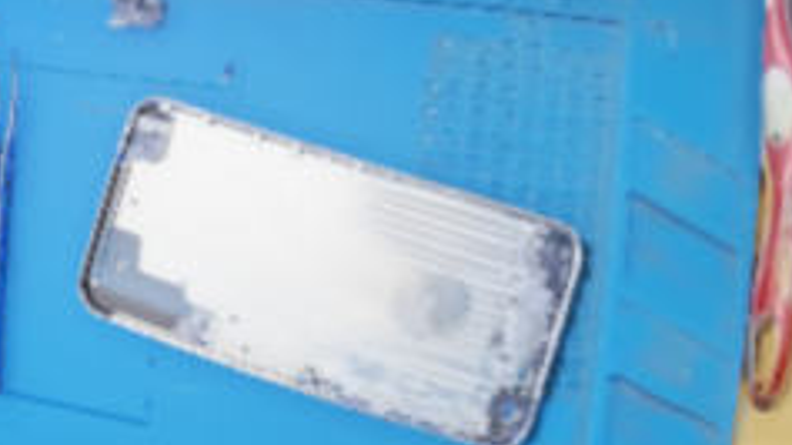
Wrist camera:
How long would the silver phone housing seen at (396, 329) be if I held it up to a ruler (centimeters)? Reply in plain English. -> 15.9cm.
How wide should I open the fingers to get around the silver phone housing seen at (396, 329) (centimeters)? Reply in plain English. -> Maybe 7.8cm.
